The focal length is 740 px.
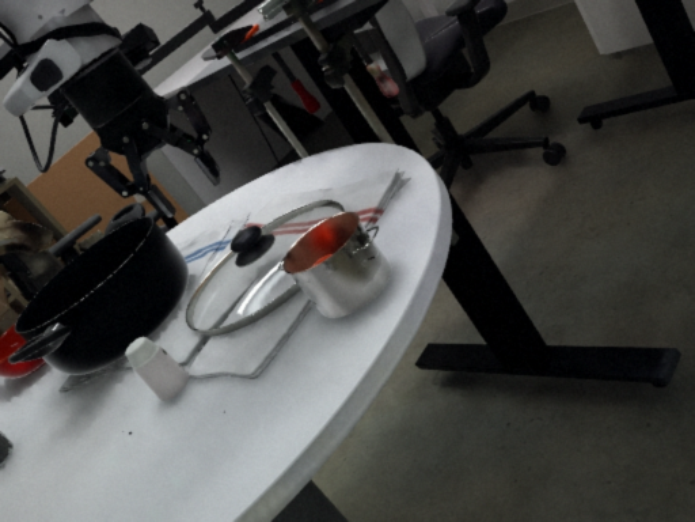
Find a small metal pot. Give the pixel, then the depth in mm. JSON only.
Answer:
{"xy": [353, 261], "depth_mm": 713}

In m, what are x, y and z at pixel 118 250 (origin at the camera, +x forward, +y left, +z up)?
(1.158, 0.359, 0.016)

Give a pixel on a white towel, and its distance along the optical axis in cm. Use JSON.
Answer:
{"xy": [238, 347], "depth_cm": 81.0}

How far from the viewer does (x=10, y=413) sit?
109.4 cm

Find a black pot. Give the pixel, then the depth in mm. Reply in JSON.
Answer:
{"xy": [122, 271], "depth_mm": 952}

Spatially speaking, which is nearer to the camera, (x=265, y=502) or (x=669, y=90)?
(x=265, y=502)

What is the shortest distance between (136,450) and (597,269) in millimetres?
1270

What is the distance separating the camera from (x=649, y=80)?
2.313m

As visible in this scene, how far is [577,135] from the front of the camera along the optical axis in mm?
2305

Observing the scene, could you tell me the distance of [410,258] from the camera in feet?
2.476

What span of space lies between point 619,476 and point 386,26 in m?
1.355

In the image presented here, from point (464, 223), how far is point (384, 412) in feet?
2.019

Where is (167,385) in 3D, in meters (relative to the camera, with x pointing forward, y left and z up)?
(0.811, 0.198, -0.137)

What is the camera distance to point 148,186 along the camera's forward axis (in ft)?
2.642

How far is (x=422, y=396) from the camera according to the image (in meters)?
1.741

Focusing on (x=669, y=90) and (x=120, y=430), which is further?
(x=669, y=90)

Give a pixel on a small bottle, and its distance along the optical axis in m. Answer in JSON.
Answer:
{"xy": [162, 371], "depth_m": 0.807}

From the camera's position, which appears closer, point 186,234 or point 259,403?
point 259,403

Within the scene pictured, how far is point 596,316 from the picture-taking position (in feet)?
5.293

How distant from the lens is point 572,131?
234.7 centimetres

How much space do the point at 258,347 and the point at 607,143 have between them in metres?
1.681
